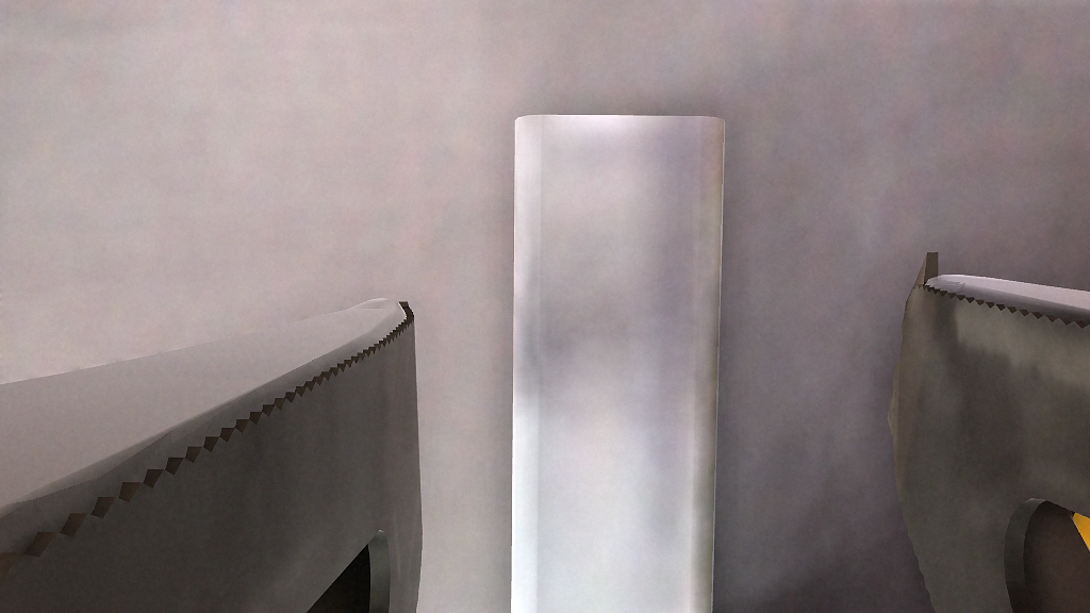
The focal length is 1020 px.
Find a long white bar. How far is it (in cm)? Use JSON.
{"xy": [649, 391], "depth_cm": 7.9}
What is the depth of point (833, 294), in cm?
11.2
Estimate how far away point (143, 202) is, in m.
0.114
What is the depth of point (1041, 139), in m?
0.113
